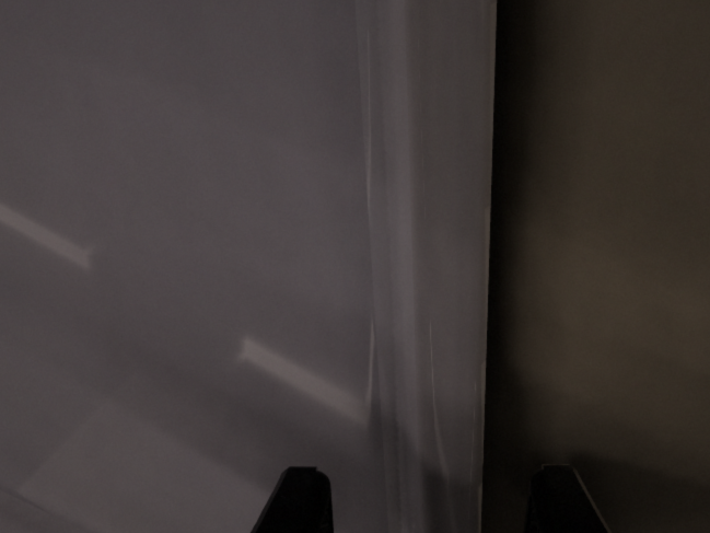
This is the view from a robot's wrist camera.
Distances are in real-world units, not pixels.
Please compute the straight-line distance between the spot at (376, 32) and the spot at (149, 476). -> 4.8 inches
Which is further into the scene, the spot at (68, 358) or the spot at (376, 32)? -> the spot at (68, 358)
Between the spot at (340, 340) and the spot at (243, 363), how far is it? -> 0.9 inches
What's nearer the camera in this picture, the spot at (340, 340) or the spot at (322, 33)? -> the spot at (322, 33)
Who's closer to the camera, the spot at (423, 520) or the spot at (149, 476)? -> the spot at (423, 520)
How far is the spot at (423, 520) away from the spot at (68, 358)? -> 3.5 inches
